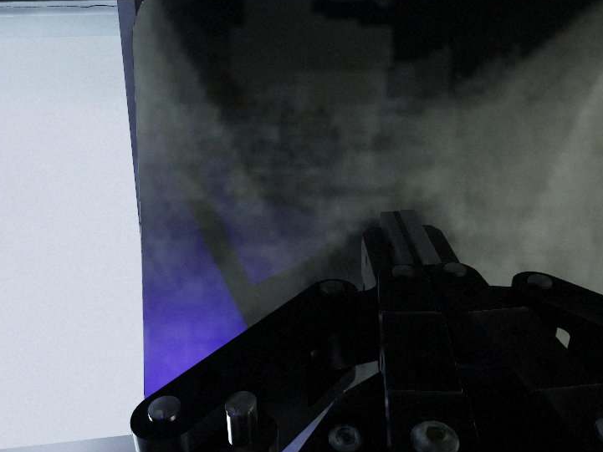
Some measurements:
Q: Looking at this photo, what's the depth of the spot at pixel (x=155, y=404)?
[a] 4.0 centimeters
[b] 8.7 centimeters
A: b
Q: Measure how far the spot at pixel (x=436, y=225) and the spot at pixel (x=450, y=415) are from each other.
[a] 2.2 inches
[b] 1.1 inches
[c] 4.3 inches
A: c
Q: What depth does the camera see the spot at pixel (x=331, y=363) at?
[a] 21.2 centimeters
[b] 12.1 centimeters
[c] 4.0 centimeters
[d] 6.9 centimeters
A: b
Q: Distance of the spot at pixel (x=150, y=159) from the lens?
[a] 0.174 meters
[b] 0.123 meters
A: a
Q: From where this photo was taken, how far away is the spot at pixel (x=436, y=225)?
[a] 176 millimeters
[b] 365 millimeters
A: a
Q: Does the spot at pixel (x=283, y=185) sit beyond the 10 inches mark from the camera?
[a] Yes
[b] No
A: b
